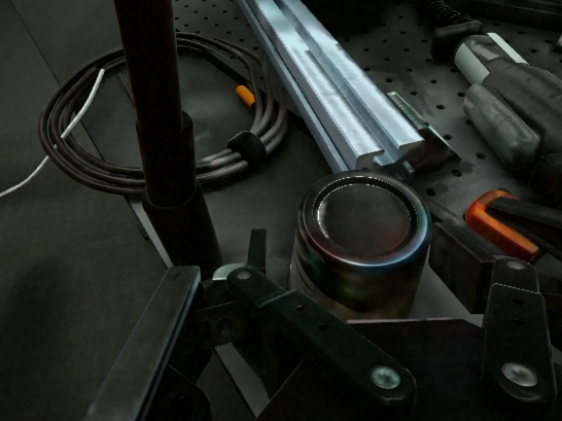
Query: Pick the farther one: the surface at (31, 295) or the white cord at (34, 173).
Result: the surface at (31, 295)
Query: Is distance camera to the surface at (167, 104) smaller than 20 cm?
Result: yes
Query: How far does the surface at (93, 405) sit from the white cord at (34, 173)? Roughly is fine.
Result: 27 cm
Query: Calculate the distance from the surface at (423, 67) to the surface at (434, 304). Roughly is fine.
Result: 22 cm
Query: Under 10 cm from the camera, the surface at (278, 164)?
Result: no
Query: Which one is more distant from the lens: the surface at (12, 306) or the surface at (93, 405)?
Result: the surface at (12, 306)
Query: What's the straight distance from the surface at (31, 295) over to the surface at (12, 306)? Roughly is fine.
Result: 5 cm
Query: The surface at (423, 67) vs the surface at (434, 304): is the first one farther from the camera?
Result: yes
